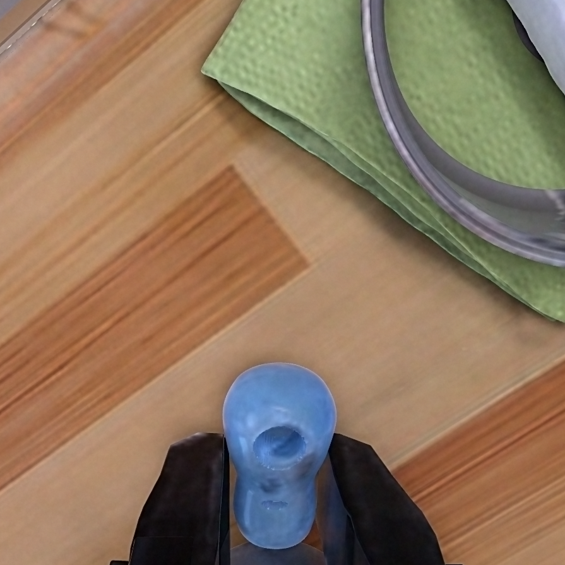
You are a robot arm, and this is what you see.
| estimated depth of the spot at pixel [309, 45] | 14.9 cm. |
| the spot at pixel [154, 504] camera depth | 13.5 cm. |
| larger camera distance the spot at pixel [476, 200] or the spot at pixel [378, 28] | The spot at pixel [476, 200]. |
| the spot at pixel [251, 84] depth from viewpoint | 15.0 cm. |
| camera-to-spot at pixel [532, 89] distance | 15.6 cm. |
| the spot at pixel [500, 255] camera range | 16.8 cm. |
